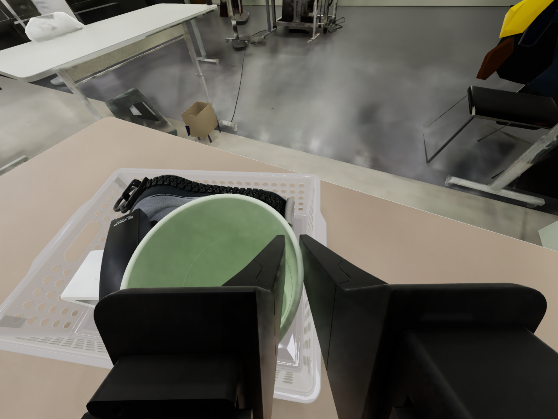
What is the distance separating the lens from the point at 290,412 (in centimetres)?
18.2

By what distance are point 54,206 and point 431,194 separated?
1.81 m

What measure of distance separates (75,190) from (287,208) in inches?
16.64

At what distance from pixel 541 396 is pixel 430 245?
0.954 feet

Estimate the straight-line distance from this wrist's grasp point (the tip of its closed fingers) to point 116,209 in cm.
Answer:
25.3

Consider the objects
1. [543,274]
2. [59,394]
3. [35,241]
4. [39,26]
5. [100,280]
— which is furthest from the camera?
[39,26]

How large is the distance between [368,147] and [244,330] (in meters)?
1.96

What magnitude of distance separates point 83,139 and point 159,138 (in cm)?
20.0

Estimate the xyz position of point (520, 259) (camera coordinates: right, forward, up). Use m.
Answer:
(0.298, 0.247, -0.062)

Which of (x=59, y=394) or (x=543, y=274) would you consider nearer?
(x=59, y=394)

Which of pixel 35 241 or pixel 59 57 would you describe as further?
pixel 59 57

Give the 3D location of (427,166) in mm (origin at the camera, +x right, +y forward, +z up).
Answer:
(1167, 1567, 337)

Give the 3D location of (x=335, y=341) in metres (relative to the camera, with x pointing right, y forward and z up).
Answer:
(0.017, 0.060, -0.040)

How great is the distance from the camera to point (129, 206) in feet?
0.77

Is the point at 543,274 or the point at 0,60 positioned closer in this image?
the point at 543,274

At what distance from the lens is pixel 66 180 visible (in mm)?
396

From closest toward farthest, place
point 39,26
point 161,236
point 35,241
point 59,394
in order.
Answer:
point 161,236 → point 59,394 → point 35,241 → point 39,26

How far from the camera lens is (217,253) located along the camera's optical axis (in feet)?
0.54

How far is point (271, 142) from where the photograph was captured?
1888 mm

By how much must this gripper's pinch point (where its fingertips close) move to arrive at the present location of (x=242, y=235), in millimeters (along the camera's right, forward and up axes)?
(-34, 47, -1)

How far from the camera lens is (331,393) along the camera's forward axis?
0.19 meters

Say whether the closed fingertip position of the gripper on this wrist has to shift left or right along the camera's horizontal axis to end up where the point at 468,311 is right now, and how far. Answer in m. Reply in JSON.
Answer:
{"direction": "right", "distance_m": 0.028}

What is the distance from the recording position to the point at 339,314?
55 millimetres

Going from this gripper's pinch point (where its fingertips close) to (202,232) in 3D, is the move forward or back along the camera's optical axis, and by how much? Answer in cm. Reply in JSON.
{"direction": "forward", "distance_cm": 2.8}

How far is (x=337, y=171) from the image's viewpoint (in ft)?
5.25

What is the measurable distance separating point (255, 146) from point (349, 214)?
5.567 ft

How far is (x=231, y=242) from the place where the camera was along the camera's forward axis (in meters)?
0.16
